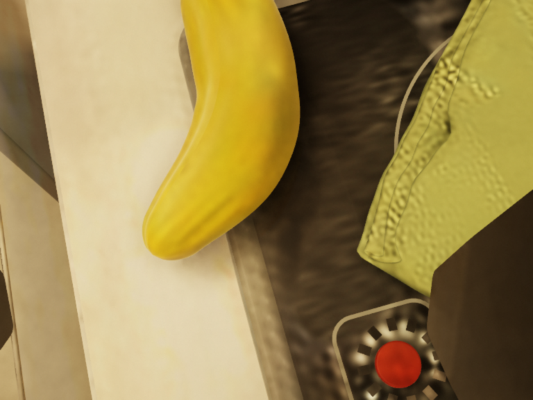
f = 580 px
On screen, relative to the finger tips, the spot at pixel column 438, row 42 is higher.
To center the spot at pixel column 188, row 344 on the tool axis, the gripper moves 1 cm left and 4 cm down.
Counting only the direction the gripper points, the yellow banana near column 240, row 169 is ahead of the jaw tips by 5 cm.
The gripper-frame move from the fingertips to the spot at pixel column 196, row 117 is 1 cm left, 1 cm up and 7 cm forward.
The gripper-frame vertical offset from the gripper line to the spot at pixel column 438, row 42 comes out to 3 cm up.
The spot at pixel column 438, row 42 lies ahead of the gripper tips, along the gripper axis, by 10 cm.
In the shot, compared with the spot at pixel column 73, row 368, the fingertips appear higher.
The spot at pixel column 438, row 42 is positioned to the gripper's right.
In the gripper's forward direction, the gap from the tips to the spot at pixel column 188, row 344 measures 5 cm.
